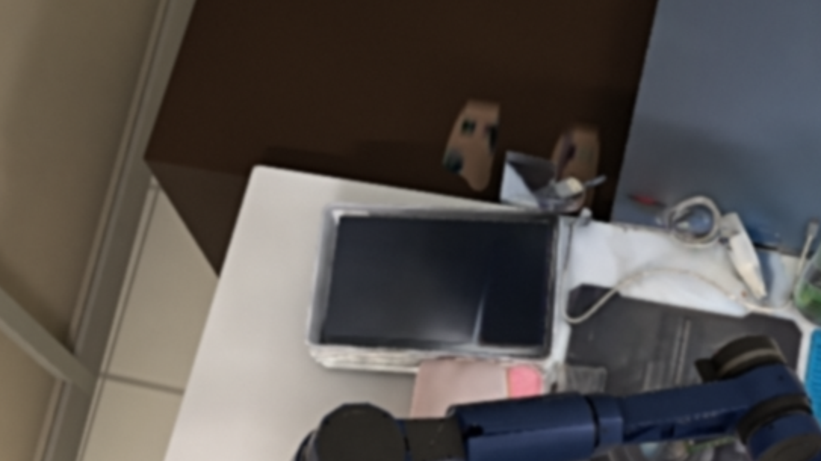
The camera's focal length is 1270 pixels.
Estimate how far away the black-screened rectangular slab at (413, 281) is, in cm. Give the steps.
Physical span ≈ 24.2 cm
Endpoints: (331, 277), (550, 289)
Span in the image = √((550 − 331)² + (289 − 277)²) = 219 px
Distance = focal length × physical span / span in the image = 1270 × 24.2 / 219 = 140.3 cm
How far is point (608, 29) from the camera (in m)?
1.607
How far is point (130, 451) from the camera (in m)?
2.370
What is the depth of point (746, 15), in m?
1.523
